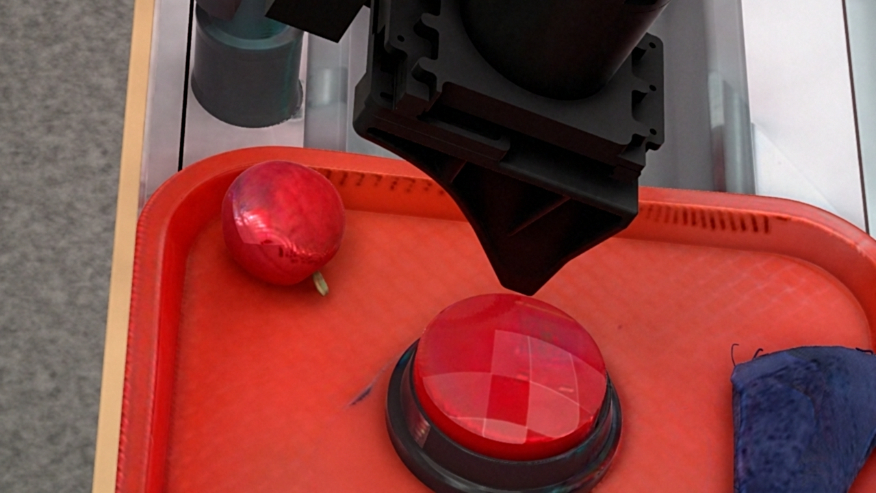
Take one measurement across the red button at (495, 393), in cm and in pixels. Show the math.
True size: about 8.5 cm
Edges: (386, 393), (617, 393)
Size in the image = 617 - 386 = 231 px
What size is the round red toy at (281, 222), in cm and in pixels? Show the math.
True size: about 4.7 cm
Edges: (221, 206), (342, 239)
Size in the image = sqrt((342 - 221)^2 + (239 - 206)^2) = 125 px
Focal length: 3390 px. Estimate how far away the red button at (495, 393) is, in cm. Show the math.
Distance from the camera = focal length * true size / size in the image = 3390 * 8.5 / 231 = 124.7 cm
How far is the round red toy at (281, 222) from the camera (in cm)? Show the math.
Distance from the camera = focal length * true size / size in the image = 3390 * 4.7 / 125 = 127.5 cm
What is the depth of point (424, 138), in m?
1.094
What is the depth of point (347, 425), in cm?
124.9
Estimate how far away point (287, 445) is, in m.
1.240
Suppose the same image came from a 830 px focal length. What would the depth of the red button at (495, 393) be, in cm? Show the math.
Distance from the camera = focal length * true size / size in the image = 830 * 8.5 / 231 = 30.5 cm
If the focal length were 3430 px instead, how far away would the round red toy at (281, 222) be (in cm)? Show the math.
Distance from the camera = focal length * true size / size in the image = 3430 * 4.7 / 125 = 129.0 cm
